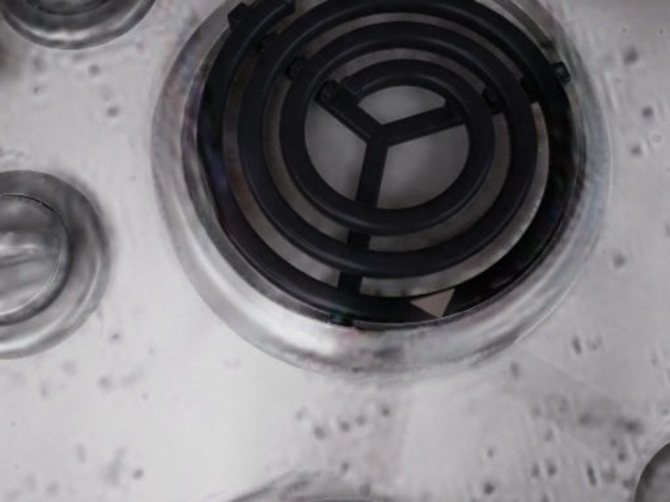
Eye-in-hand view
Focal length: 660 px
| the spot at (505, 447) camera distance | 18 cm. |
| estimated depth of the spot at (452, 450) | 18 cm. |
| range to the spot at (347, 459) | 17 cm. |
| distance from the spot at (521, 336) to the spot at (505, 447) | 3 cm. |
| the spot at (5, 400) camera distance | 18 cm. |
